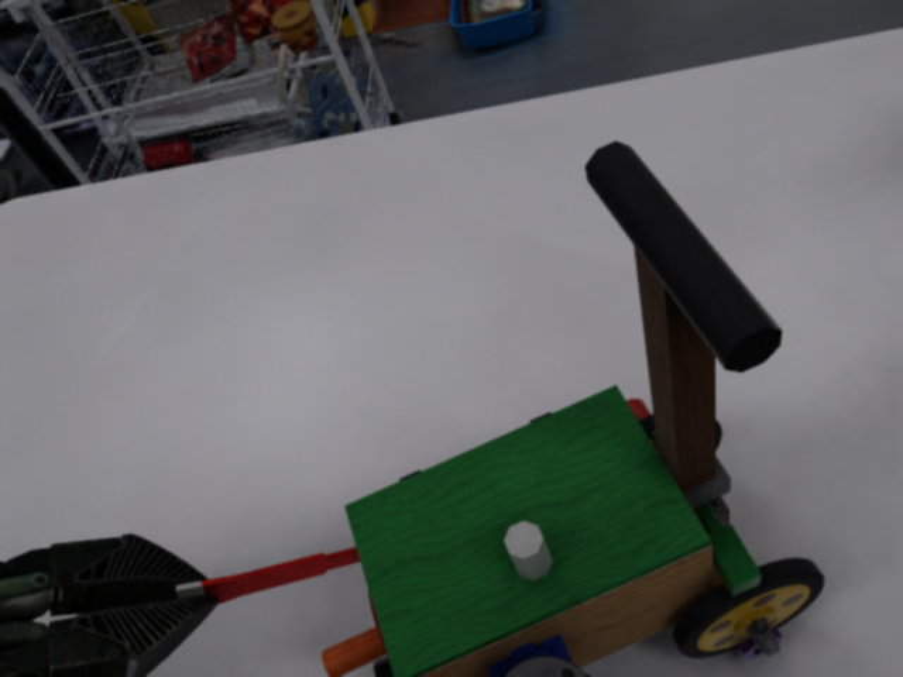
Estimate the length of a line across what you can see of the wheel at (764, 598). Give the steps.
True size ≈ 7.8 cm
Edge pixels: (674, 642), (820, 572)
Apparent size = √((820 − 674)² + (642 − 572)²) = 162 px
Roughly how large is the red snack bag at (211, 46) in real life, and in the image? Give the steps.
True size ≈ 11.3 cm
Edge pixels: (185, 58), (235, 37)
Apparent size = √((235 − 185)² + (58 − 37)²) = 54 px
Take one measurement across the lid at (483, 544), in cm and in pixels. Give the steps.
True size ≈ 14.8 cm
Edge pixels: (371, 595), (664, 463)
Apparent size = √((664 − 371)² + (595 − 463)²) = 321 px
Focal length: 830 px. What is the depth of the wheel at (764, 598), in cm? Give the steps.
Depth = focal length × true size / apparent size = 830 × 7.8 / 162 = 40.0 cm
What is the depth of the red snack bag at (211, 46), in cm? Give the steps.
Depth = focal length × true size / apparent size = 830 × 11.3 / 54 = 173.7 cm
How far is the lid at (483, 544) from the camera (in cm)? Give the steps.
Depth = focal length × true size / apparent size = 830 × 14.8 / 321 = 38.3 cm
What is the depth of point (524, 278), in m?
0.637
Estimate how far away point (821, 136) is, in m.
0.648
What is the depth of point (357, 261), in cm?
69.4
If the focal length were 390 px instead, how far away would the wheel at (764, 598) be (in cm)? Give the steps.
Depth = focal length × true size / apparent size = 390 × 7.8 / 162 = 18.8 cm
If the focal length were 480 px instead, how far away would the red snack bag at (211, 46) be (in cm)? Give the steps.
Depth = focal length × true size / apparent size = 480 × 11.3 / 54 = 100.4 cm
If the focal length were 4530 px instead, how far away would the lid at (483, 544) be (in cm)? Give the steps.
Depth = focal length × true size / apparent size = 4530 × 14.8 / 321 = 208.9 cm
